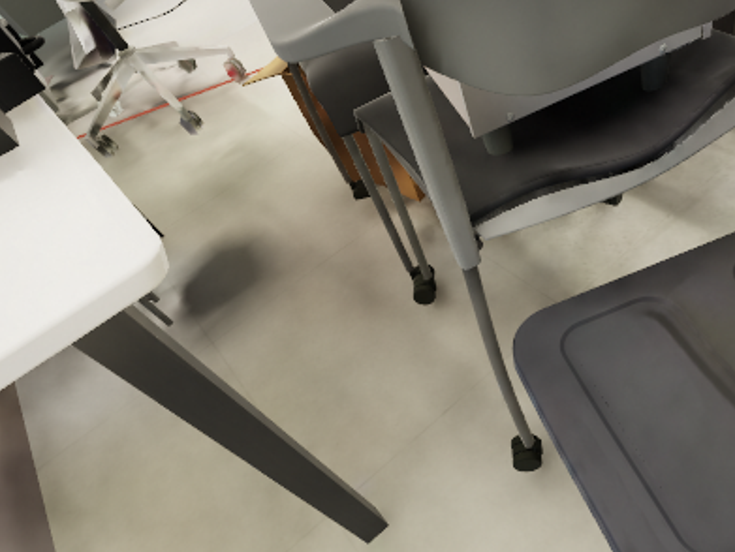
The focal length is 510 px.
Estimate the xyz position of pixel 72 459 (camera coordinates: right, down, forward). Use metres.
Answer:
(-0.621, 0.422, 1.267)

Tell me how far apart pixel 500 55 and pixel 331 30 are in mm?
143

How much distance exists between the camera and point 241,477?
1.034m

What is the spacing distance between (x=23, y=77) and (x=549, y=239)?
89.4cm

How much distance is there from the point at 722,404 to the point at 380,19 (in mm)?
493

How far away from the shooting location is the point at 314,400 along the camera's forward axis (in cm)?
109.6

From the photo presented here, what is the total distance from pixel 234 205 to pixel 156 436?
805mm

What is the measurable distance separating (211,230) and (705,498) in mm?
1569

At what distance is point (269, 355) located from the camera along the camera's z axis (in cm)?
124.9

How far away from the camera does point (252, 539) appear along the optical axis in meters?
0.924

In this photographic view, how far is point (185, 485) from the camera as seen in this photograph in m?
1.080

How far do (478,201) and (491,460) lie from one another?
483mm

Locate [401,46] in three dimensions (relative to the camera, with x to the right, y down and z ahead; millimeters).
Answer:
(38, -185, 473)

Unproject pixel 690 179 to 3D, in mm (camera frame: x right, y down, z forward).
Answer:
(758, -233, 1100)

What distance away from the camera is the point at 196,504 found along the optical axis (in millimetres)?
1035

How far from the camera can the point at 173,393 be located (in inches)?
21.03

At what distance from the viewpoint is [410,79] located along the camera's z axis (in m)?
0.485

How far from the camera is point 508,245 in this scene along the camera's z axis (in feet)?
3.906
